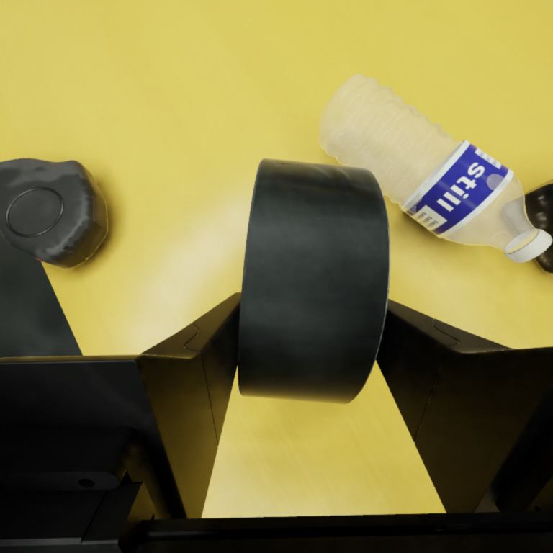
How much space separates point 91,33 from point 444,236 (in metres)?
0.42

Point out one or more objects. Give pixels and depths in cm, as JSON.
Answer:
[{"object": "clear plastic water bottle", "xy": [479, 194], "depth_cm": 16.6}, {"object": "black tape roll", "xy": [339, 294], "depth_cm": 8.1}, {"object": "black tape measure", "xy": [53, 205], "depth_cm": 20.1}]

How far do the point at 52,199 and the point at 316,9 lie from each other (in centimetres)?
33.4

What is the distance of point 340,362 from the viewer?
8.7 centimetres

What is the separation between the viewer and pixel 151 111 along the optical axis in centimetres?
25.2

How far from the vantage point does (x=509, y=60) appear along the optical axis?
0.26 metres

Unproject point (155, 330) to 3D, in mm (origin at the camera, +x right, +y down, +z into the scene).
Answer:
(-105, 47, 213)

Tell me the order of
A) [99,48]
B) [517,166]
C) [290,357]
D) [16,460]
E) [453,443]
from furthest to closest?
[99,48] > [517,166] > [290,357] > [453,443] > [16,460]

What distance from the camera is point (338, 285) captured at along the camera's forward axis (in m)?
0.08

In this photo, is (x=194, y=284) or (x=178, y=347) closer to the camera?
(x=178, y=347)

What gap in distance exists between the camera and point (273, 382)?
9.5 centimetres

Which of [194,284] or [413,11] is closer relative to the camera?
[194,284]

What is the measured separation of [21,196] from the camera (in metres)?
0.20

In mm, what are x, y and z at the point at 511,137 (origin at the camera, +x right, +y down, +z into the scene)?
(231, -136, 241)

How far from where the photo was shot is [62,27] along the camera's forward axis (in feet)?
0.89

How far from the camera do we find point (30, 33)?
27.1 centimetres

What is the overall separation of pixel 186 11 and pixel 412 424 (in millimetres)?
421

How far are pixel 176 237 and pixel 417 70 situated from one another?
0.30 m
